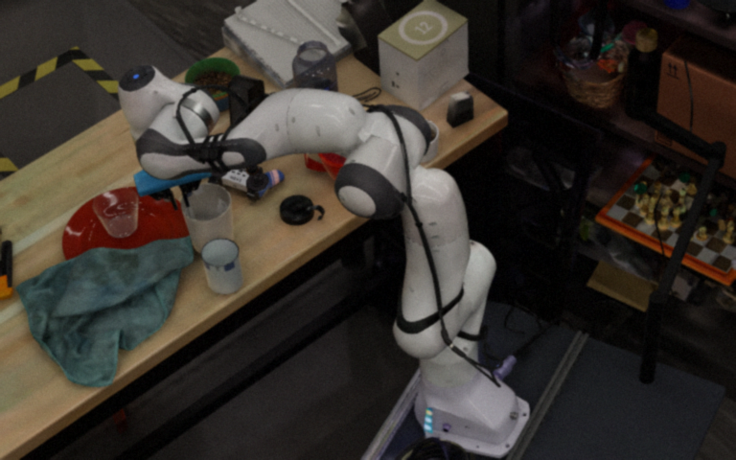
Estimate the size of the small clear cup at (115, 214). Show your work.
Actual size: about 10.3 cm
Edges: (115, 185), (115, 237)
Size in pixels = 237 - 185 = 52 px
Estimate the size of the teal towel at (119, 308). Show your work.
Actual size: about 29.1 cm
Edges: (39, 344), (179, 282)
Size in pixels = sqrt((179 - 39)^2 + (344 - 282)^2) = 153 px
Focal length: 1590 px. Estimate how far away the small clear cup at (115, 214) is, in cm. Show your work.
Depth = focal length * actual size / size in pixels = 1590 * 10.3 / 52 = 314.9 cm
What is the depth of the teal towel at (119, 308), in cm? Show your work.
Depth = focal length * actual size / size in pixels = 1590 * 29.1 / 153 = 302.4 cm
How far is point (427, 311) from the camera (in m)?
2.749
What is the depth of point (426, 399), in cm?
300.3
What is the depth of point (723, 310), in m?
4.087
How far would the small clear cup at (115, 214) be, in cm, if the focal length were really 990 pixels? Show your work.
Depth = focal length * actual size / size in pixels = 990 * 10.3 / 52 = 196.1 cm
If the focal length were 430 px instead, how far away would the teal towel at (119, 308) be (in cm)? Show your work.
Depth = focal length * actual size / size in pixels = 430 * 29.1 / 153 = 81.8 cm
